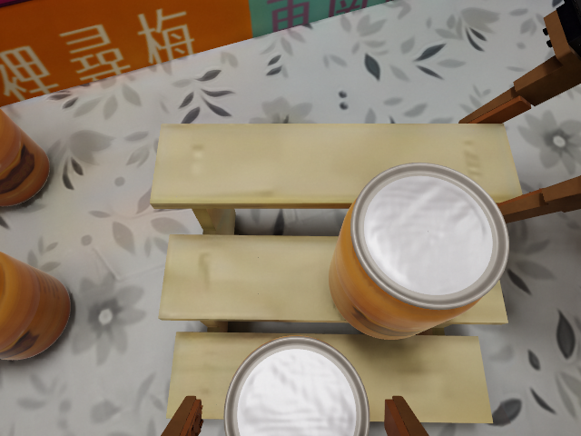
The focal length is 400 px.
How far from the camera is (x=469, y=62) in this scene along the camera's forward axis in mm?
414

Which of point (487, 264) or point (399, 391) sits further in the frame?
point (399, 391)

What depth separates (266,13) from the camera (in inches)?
16.20

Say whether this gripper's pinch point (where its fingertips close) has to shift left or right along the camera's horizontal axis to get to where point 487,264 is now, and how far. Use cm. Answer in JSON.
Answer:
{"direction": "right", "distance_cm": 7.4}

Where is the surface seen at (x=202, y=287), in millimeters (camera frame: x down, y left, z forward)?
(41, 52, 235)

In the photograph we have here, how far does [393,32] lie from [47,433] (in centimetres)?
47.5

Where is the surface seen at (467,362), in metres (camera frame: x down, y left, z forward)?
(0.093, -0.114, 0.256)

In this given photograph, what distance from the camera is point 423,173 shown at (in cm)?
16.9

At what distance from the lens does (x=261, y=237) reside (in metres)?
0.248

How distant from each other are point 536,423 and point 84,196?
0.399 metres

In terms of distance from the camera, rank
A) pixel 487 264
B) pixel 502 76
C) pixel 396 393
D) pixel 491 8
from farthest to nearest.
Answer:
1. pixel 491 8
2. pixel 502 76
3. pixel 396 393
4. pixel 487 264

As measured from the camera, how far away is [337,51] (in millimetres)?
419

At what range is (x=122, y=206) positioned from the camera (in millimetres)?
349

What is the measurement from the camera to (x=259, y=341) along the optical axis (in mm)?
262

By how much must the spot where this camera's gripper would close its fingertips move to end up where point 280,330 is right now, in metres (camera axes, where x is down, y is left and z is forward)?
(0.008, 0.009, 0.148)

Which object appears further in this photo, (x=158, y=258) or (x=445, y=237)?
(x=158, y=258)

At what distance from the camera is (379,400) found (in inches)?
9.76

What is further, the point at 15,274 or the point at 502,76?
the point at 502,76

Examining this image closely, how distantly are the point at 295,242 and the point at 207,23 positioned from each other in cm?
27.2

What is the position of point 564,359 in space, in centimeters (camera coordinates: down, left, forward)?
(10.6, -20.5, 29.9)

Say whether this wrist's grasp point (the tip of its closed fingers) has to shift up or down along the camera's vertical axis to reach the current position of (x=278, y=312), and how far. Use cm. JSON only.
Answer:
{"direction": "up", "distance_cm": 2.4}

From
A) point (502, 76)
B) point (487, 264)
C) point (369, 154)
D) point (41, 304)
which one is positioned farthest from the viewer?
point (502, 76)

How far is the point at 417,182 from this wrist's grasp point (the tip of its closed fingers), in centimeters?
10.7

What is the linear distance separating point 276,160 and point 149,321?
0.176 metres

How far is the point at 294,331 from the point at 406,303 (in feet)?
0.556

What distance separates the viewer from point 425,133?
22.9 cm

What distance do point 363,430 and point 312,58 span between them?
357 mm
